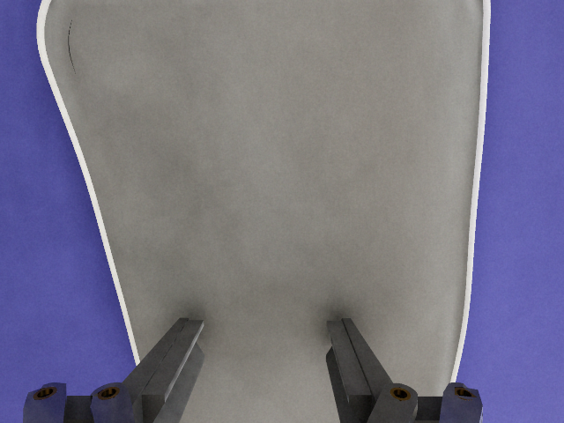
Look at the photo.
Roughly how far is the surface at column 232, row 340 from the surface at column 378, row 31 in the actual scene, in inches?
6.3 in
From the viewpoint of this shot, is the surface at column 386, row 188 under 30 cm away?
yes
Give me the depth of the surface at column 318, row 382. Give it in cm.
18.9 cm
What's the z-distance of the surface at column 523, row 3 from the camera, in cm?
15.7 cm
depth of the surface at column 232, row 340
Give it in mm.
179 mm
